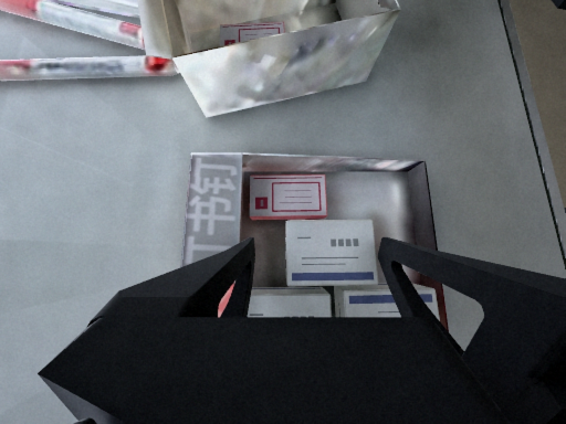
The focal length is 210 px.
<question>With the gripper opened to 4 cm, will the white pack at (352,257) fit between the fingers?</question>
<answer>no</answer>
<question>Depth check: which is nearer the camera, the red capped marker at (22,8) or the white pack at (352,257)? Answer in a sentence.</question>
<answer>The white pack is closer.</answer>
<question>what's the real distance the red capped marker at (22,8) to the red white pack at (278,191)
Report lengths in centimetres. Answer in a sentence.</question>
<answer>It comes to 27.2 cm.</answer>
